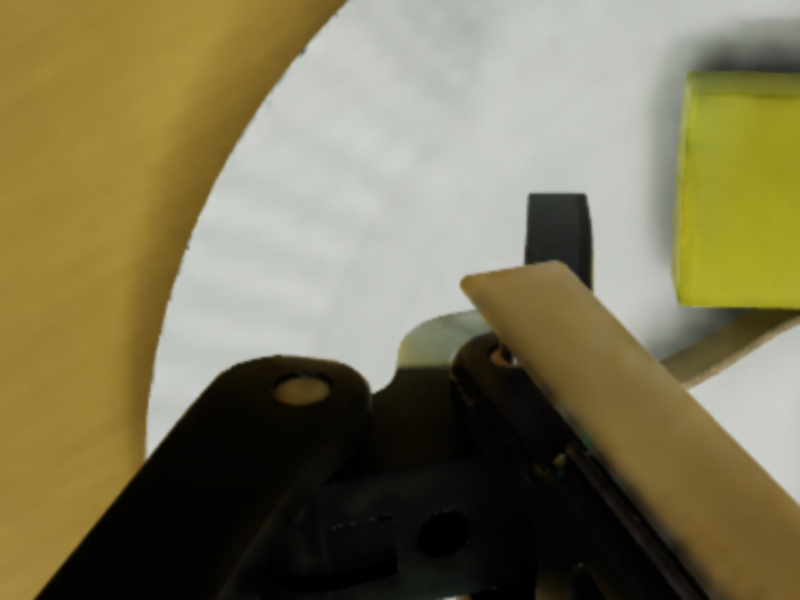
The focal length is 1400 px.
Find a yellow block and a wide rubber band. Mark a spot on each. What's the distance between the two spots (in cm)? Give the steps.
Yellow block: at (747, 149), depth ~ 19.5 cm
Wide rubber band: at (747, 332), depth ~ 21.1 cm
Offset across the image ~ 2.6 cm
Depth offset = 21.1 - 19.5 = 1.6 cm
Distance = sqrt(offset across the image**2 + depth offset**2) = sqrt(2.6**2 + 1.6**2) = 3.1 cm
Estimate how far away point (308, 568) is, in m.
0.121
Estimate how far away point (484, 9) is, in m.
0.188
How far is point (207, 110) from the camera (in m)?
0.205
